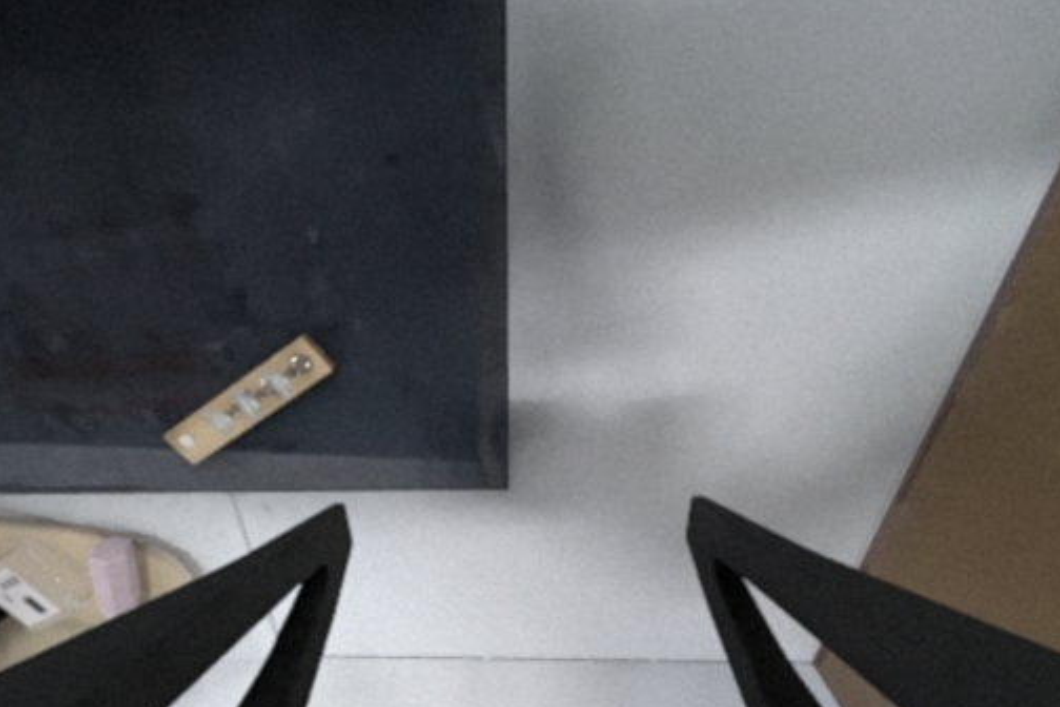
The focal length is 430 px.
1. I need the width of the clear plastic box @ x=32, y=581. Roughly is fine.
For the clear plastic box @ x=32, y=581, the width is 0.06m.
2. What's the range from the camera to the clear plastic box @ x=32, y=581? Roughly is fine.
The clear plastic box @ x=32, y=581 sits 0.28m from the camera.
